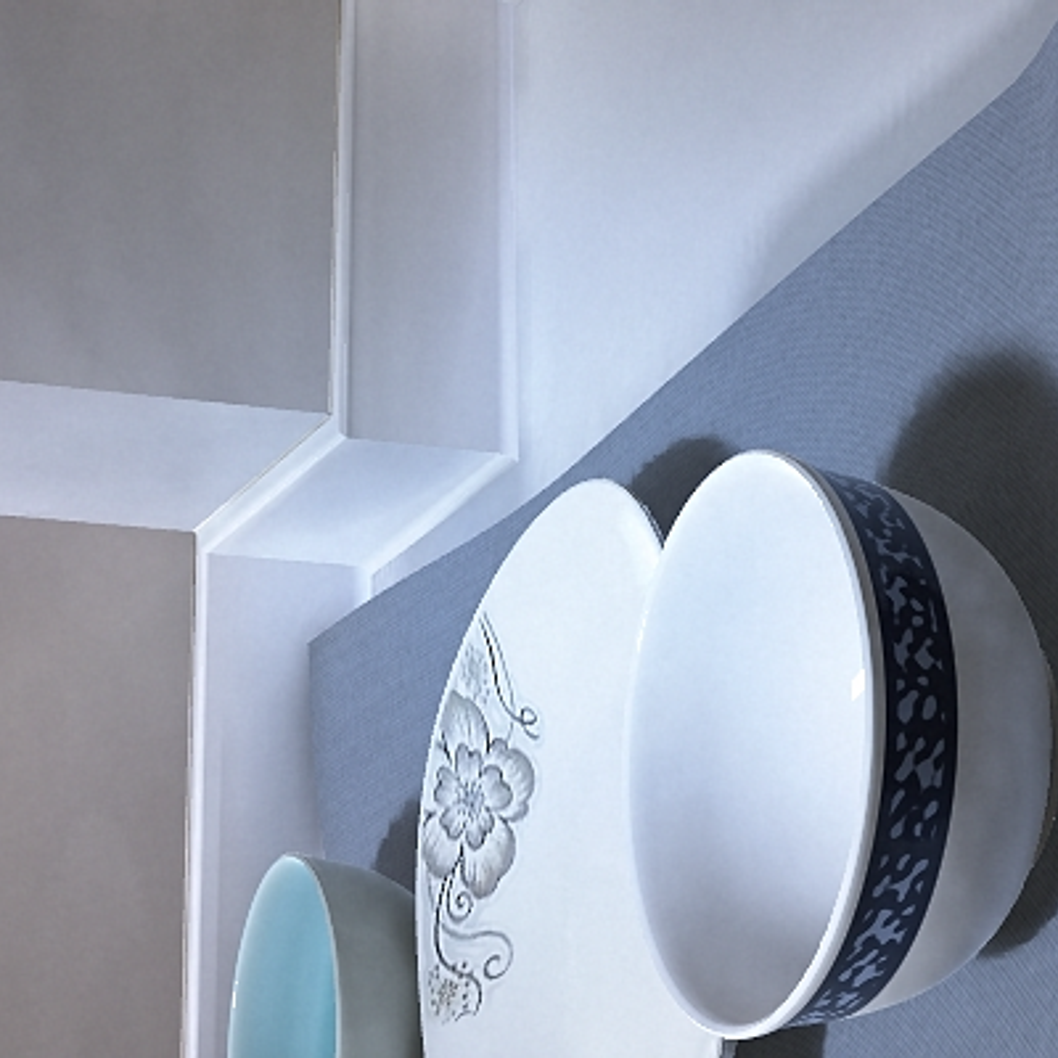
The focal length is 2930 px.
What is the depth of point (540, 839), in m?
0.83
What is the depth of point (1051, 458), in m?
0.60
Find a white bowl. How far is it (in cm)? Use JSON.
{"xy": [845, 810], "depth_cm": 64.4}
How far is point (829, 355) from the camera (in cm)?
70.5
